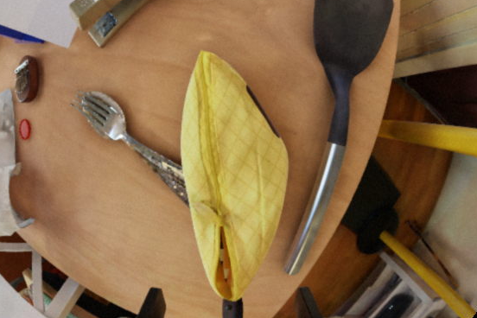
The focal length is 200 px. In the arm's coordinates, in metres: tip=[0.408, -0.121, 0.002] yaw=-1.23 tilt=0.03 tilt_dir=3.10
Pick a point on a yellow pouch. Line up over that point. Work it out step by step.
Yellow pouch: at (226, 136)
Spot straight below the gripper: (230, 256)
Gap right in the image: about -0.003 m
Gap up in the image: about 0.096 m
Image right, in the arm's axes = (cos(yaw), sin(yaw)) = (cos(-1.23), sin(-1.23)) = (0.334, -0.942)
Image up, in the arm's axes = (-sin(yaw), cos(yaw)) = (0.942, 0.334)
Move = gap right * image right + gap up * image up = -0.003 * (0.334, -0.942) + 0.096 * (0.942, 0.334) = (0.089, 0.035) m
Goal = tip + move = (0.408, -0.121) + (0.089, 0.035) = (0.497, -0.086) m
Length of the move = sqrt(0.089^2 + 0.035^2) = 0.096 m
Lined up to begin with (within 0.02 m)? 0.096 >= 0.02, so no
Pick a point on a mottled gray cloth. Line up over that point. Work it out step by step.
Mottled gray cloth: at (3, 163)
Spot straight below the gripper: (230, 256)
Gap right in the image: about -0.355 m
Gap up in the image: about 0.056 m
Image right, in the arm's axes = (cos(yaw), sin(yaw)) = (cos(-1.23), sin(-1.23)) = (0.334, -0.942)
Image up, in the arm's axes = (-sin(yaw), cos(yaw)) = (0.942, 0.334)
Move = gap right * image right + gap up * image up = -0.355 * (0.334, -0.942) + 0.056 * (0.942, 0.334) = (-0.066, 0.353) m
Goal = tip + move = (0.408, -0.121) + (-0.066, 0.353) = (0.342, 0.232) m
Length of the move = sqrt((-0.066)^2 + 0.353^2) = 0.359 m
Lined up to begin with (within 0.02 m)? 0.359 >= 0.02, so no
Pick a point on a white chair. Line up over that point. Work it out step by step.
White chair: at (63, 301)
Spot straight below the gripper: (230, 256)
Gap right in the image: about -0.325 m
Gap up in the image: about -0.221 m
Image right, in the arm's axes = (cos(yaw), sin(yaw)) = (cos(-1.23), sin(-1.23)) = (0.334, -0.942)
Image up, in the arm's axes = (-sin(yaw), cos(yaw)) = (0.942, 0.334)
Move = gap right * image right + gap up * image up = -0.325 * (0.334, -0.942) + (-0.221) * (0.942, 0.334) = (-0.317, 0.232) m
Goal = tip + move = (0.408, -0.121) + (-0.317, 0.232) = (0.091, 0.111) m
Length of the move = sqrt((-0.317)^2 + 0.232^2) = 0.393 m
Lined up to begin with (within 0.02 m)? 0.393 >= 0.02, so no
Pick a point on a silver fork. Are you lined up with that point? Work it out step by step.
Silver fork: at (114, 121)
Spot straight below the gripper: (230, 256)
Gap right in the image: about -0.122 m
Gap up in the image: about 0.108 m
Image right, in the arm's axes = (cos(yaw), sin(yaw)) = (cos(-1.23), sin(-1.23)) = (0.334, -0.942)
Image up, in the arm's axes = (-sin(yaw), cos(yaw)) = (0.942, 0.334)
Move = gap right * image right + gap up * image up = -0.122 * (0.334, -0.942) + 0.108 * (0.942, 0.334) = (0.061, 0.151) m
Goal = tip + move = (0.408, -0.121) + (0.061, 0.151) = (0.469, 0.030) m
Length of the move = sqrt(0.061^2 + 0.151^2) = 0.163 m
Lined up (within 0.02 m)? 0.163 >= 0.02, so no
